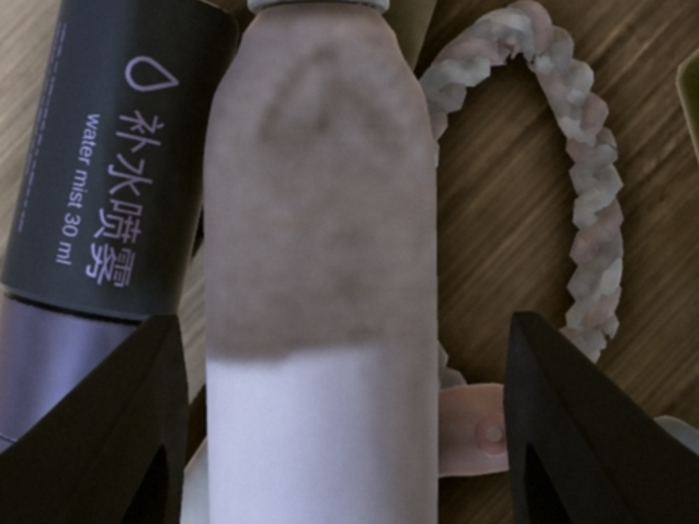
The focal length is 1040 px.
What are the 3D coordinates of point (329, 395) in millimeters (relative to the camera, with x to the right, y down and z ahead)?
(-3, 19, 146)

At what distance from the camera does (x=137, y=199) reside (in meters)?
0.146

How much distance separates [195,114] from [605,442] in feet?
0.286

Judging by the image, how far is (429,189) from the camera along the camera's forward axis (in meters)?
0.147

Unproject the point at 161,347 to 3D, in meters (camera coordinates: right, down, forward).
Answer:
(-0.019, 0.009, 0.105)

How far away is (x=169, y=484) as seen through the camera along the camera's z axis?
0.359 ft

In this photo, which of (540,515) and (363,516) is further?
(363,516)

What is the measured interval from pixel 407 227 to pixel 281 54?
0.030 m

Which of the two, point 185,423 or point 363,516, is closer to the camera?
point 185,423

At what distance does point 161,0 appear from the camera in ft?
0.475

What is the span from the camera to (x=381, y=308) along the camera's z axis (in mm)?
146

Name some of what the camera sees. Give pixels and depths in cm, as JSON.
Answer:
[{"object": "braided hair tie", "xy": [561, 89], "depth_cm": 16.4}, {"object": "cosmetic tube", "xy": [331, 422], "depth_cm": 14.7}]

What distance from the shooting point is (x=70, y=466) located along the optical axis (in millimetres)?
80

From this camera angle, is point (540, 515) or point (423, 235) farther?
point (423, 235)

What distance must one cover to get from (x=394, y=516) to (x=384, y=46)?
0.217 feet

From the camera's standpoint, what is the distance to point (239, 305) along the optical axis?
14.5 centimetres

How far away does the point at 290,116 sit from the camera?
0.141 meters

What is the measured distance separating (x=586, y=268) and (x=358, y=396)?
4.3 centimetres
